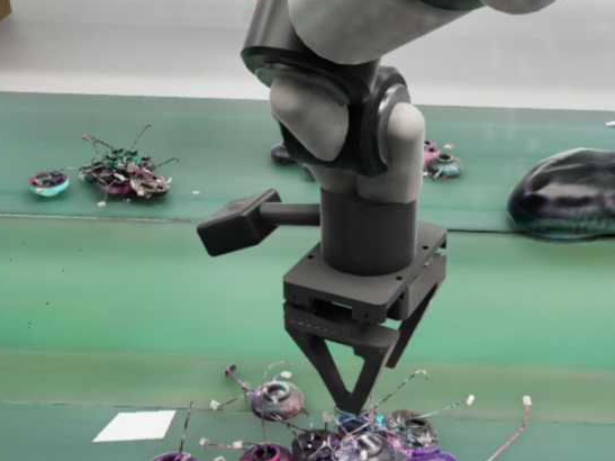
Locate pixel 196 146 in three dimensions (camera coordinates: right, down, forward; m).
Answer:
(-0.137, -0.104, 1.242)

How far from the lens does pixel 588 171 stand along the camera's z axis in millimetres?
1061

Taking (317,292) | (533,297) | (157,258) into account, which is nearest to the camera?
(317,292)

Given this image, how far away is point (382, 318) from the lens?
1.770 feet

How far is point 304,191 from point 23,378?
1.339 ft

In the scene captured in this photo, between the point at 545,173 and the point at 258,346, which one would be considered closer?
the point at 258,346

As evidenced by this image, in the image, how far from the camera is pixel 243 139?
4.127ft

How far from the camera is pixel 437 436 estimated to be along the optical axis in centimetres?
73.6

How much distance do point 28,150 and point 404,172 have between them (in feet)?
2.698

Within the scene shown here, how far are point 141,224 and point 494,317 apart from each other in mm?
399

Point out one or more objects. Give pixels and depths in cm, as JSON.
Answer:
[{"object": "small white card", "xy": [123, 427], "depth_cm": 77.3}, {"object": "black bag", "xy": [561, 190], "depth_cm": 102.8}]

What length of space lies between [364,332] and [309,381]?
0.267 metres

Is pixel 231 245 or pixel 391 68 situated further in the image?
pixel 231 245

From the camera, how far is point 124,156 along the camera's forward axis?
1.130m

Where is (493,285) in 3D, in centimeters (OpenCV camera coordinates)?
(18.1, 5.3, 94.3)

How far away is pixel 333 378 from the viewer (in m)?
0.597

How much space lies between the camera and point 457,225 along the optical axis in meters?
1.050

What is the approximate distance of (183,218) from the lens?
107.6 centimetres
